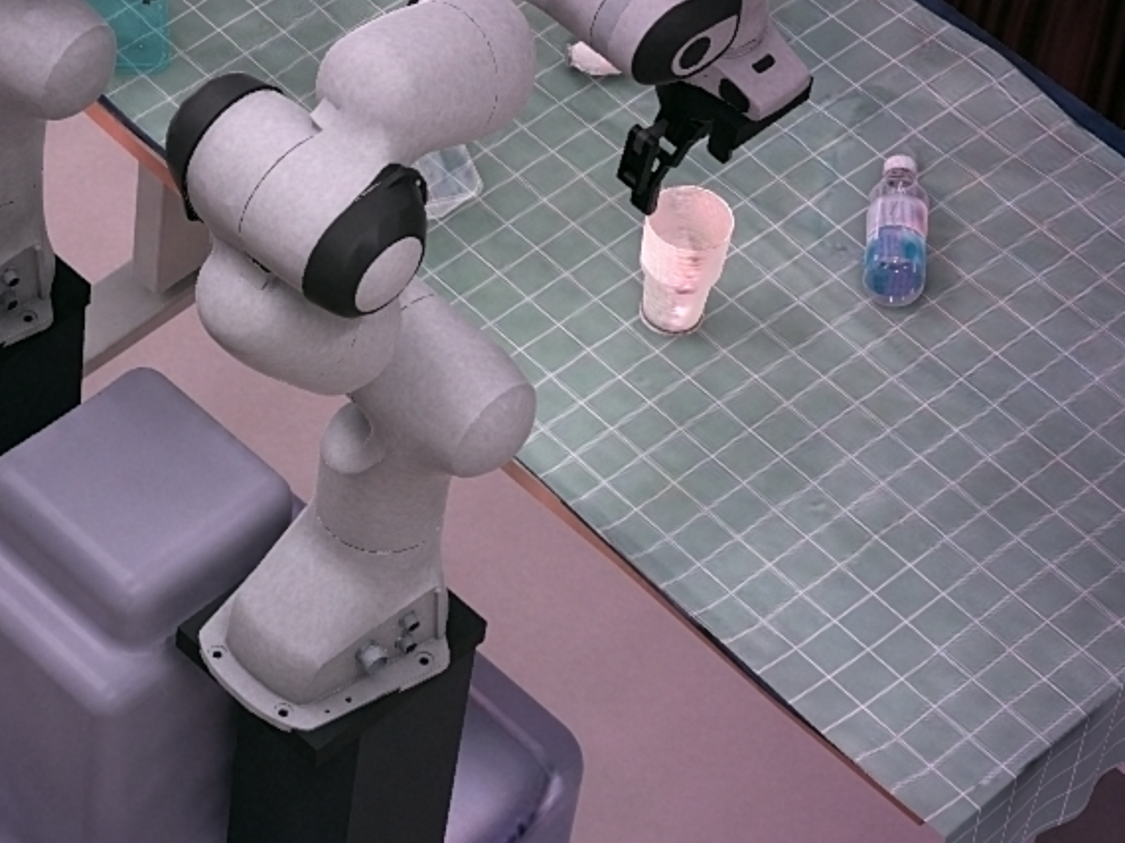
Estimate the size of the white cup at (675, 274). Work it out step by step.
Physical size ≈ 14.3 cm
Edges: (660, 333), (698, 187)
Size in pixels = √((698 - 660)² + (333 - 187)²) = 151 px
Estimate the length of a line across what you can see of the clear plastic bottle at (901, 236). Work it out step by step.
Physical size ≈ 5.3 cm
Edges: (866, 235), (925, 238)
Size in pixels = √((925 - 866)² + (238 - 235)²) = 59 px
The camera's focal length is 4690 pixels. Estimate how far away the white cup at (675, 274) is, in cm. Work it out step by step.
Distance from the camera = focal length × physical size / size in pixels = 4690 × 14.3 / 151 = 444.2 cm
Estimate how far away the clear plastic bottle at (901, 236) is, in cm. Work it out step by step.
Distance from the camera = focal length × physical size / size in pixels = 4690 × 5.3 / 59 = 421.3 cm
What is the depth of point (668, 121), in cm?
383.4
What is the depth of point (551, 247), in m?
4.304
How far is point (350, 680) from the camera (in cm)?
393.1
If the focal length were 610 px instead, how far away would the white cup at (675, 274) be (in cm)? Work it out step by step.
Distance from the camera = focal length × physical size / size in pixels = 610 × 14.3 / 151 = 57.8 cm
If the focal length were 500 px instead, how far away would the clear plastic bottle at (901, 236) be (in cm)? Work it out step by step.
Distance from the camera = focal length × physical size / size in pixels = 500 × 5.3 / 59 = 44.9 cm
